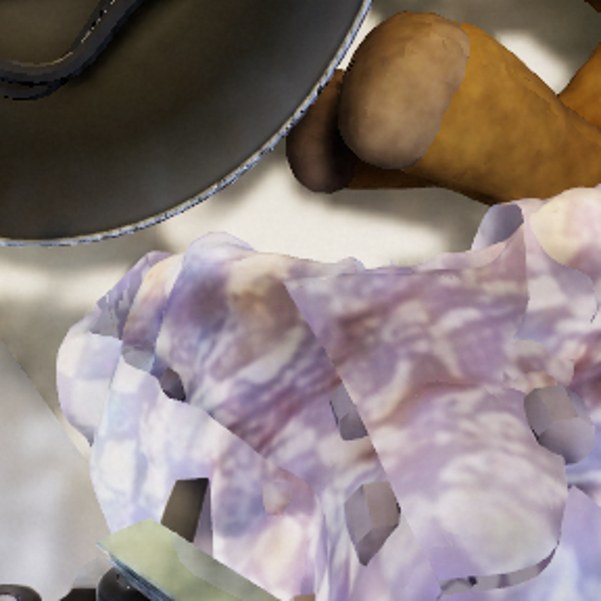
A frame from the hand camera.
fingertip-to-spot at pixel x=266, y=407 distance (centimeters) = 3.7
